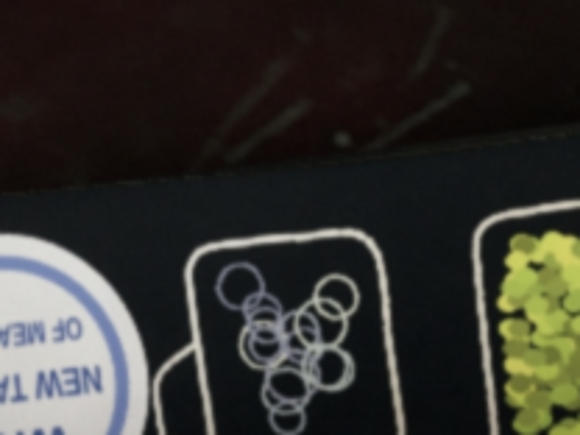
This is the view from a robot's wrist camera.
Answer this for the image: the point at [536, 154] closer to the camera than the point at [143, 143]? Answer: yep
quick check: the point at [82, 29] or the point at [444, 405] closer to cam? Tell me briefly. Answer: the point at [444, 405]
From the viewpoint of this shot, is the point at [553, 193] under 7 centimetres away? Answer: nope
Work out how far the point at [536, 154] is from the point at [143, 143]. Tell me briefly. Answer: 6 centimetres or so.
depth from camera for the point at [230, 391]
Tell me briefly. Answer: Somewhere near 11 centimetres.
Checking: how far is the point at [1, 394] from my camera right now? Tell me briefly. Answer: Approximately 11 centimetres.
